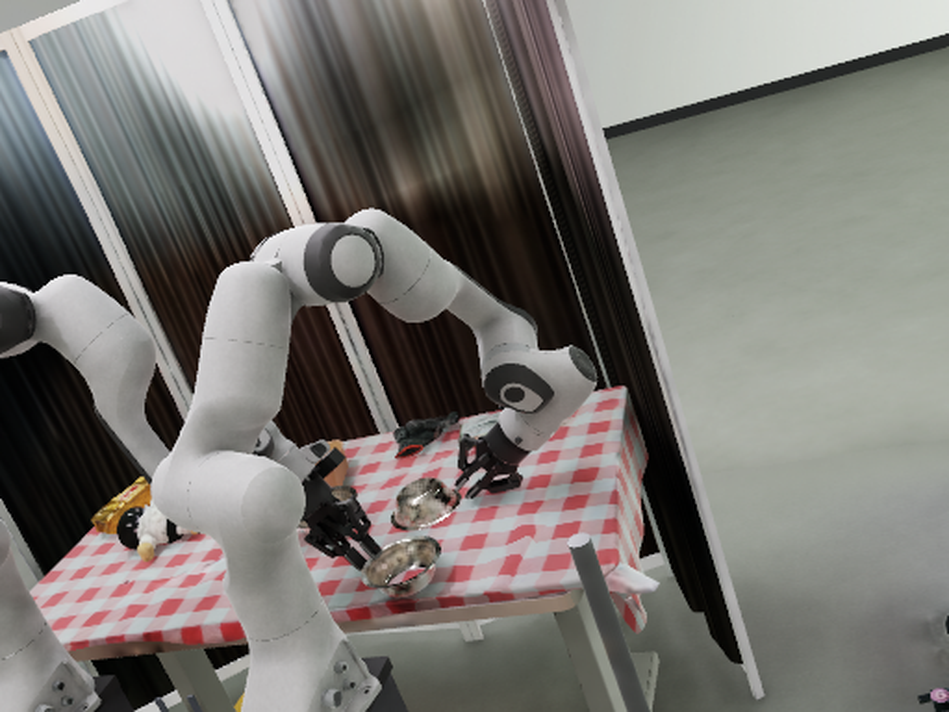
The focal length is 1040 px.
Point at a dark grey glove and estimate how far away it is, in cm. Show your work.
Pixel: (412, 432)
Edge pixels: (398, 445), (457, 415)
Size in the image = √((457 − 398)² + (445 − 415)²) = 66 px
Real size ≈ 13.3 cm
Depth = focal length × real size / size in the image = 1040 × 13.3 / 66 = 209.6 cm
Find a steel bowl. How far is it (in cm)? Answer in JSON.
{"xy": [388, 562], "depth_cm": 168.6}
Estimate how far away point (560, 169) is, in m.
1.899
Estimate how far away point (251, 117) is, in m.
2.085
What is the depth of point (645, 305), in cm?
175.8
